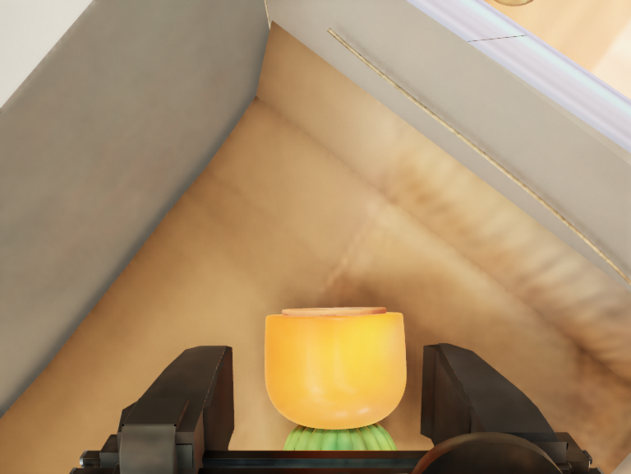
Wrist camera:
farther of point column 371, row 234 and the orange toy at pixel column 356, row 374 ... point column 371, row 234
nearest pick (point column 492, row 227, point column 274, row 239) ... point column 492, row 227
measured depth of point column 217, row 289 ... 18.8 cm
depth of point column 264, row 134 ... 18.8 cm
nearer the camera, point column 253, row 241 or point column 545, row 260 ... point column 545, row 260
distance from the orange toy at pixel column 356, row 374 to point column 274, row 239 ... 5.7 cm
d(point column 545, row 260, point column 264, row 134) ... 8.7 cm
